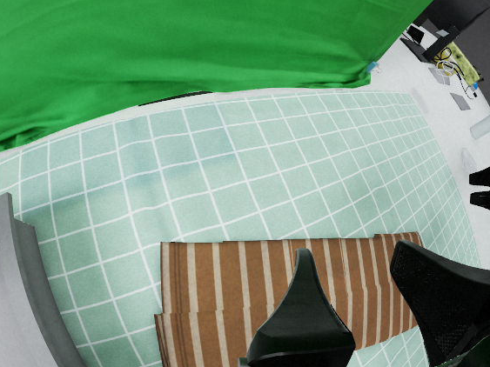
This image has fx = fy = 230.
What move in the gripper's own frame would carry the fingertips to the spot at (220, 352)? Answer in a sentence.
To land the fingertips on the spot at (220, 352), translate the gripper 90 mm to the left, 142 mm down and 31 mm forward.
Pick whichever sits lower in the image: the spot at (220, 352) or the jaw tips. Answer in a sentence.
The spot at (220, 352) is lower in the image.
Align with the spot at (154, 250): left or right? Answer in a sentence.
With the gripper as reference, the spot at (154, 250) sits to the left.
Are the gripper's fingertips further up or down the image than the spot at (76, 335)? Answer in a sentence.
The gripper's fingertips are further up in the image.
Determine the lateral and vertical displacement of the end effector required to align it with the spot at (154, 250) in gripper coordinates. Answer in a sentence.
The alignment correction needed for the spot at (154, 250) in the gripper's own frame is 159 mm to the left and 54 mm down.
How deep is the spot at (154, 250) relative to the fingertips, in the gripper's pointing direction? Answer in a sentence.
Along where the gripper points, the separation between its tips and the spot at (154, 250) is 83 mm.
